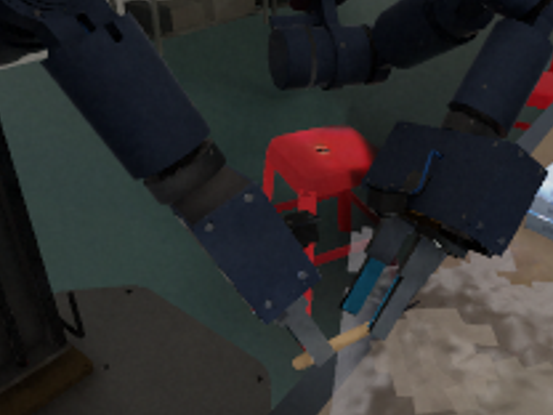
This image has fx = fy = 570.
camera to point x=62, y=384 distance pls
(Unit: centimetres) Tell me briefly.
Close to 103.5 cm.
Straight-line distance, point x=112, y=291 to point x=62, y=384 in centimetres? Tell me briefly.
Best guess: 24.3 cm.
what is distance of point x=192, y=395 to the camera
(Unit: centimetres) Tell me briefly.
It's roughly 101.1 cm from the lens.
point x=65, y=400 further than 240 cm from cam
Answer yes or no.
no
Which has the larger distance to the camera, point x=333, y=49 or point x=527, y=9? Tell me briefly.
point x=333, y=49
